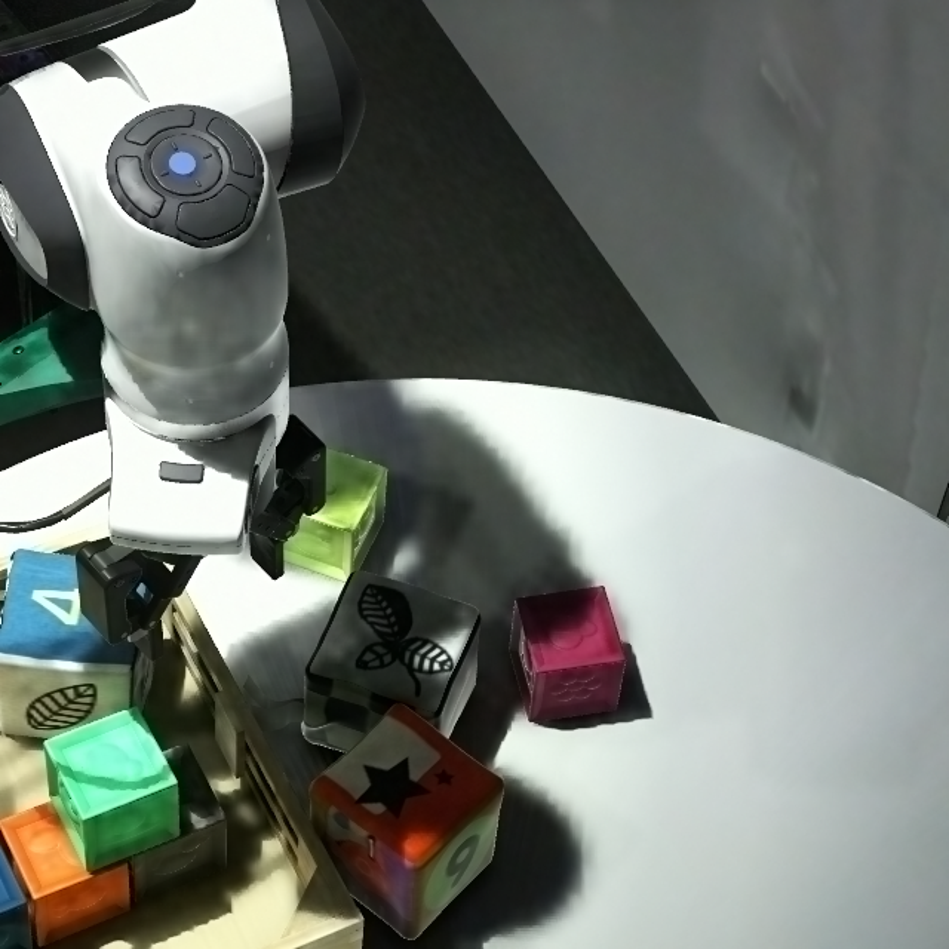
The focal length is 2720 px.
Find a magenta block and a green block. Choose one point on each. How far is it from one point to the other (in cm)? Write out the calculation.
Magenta block: pixel (555, 629), depth: about 156.9 cm
Green block: pixel (108, 780), depth: about 141.9 cm
Difference across the image: about 24.8 cm
Depth difference = 156.9 - 141.9 = 15.0 cm
Straight-line distance = sqrt(difference across the image^2 + depth difference^2) = sqrt(24.8^2 + 15.0^2) = 29.0 cm
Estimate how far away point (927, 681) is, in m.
1.628
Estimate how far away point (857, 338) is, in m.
2.385
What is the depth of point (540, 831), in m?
1.545
